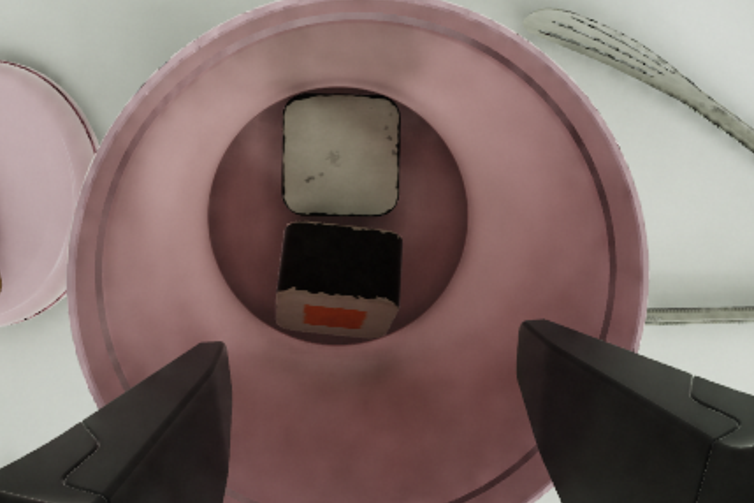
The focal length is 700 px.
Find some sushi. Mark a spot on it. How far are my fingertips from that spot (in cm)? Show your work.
Where the fingertips would meet: at (375, 364), depth ≈ 11.0 cm
Sushi: at (348, 150), depth ≈ 23.2 cm
Ahead = object depth − fingertip depth = 23.2 − 11.0 = 12.2 cm
Right of the fingertips ≈ 0.1 cm
Down from the fingertips ≈ -5.0 cm
Total distance = √(ahead² + right² + down²) = √(12.2² + 0.1² + (-5.0)²) = 13.2 cm
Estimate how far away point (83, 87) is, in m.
0.26
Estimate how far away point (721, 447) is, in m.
0.06
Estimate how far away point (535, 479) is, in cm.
12.4
